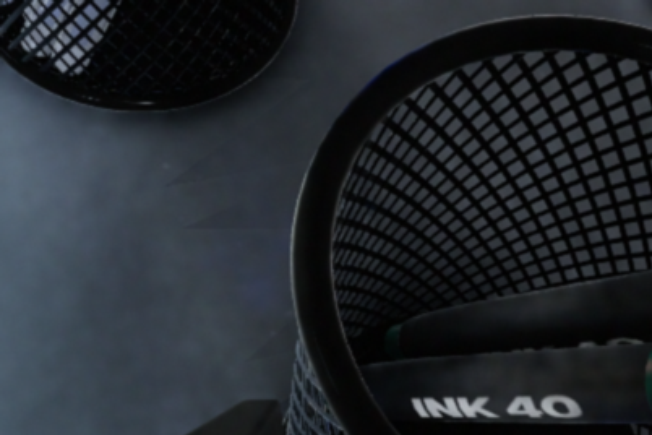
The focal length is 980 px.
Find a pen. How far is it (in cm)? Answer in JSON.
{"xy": [594, 369], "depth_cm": 14.9}
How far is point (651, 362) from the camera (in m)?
0.140
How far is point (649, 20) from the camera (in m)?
0.289
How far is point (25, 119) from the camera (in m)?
0.237
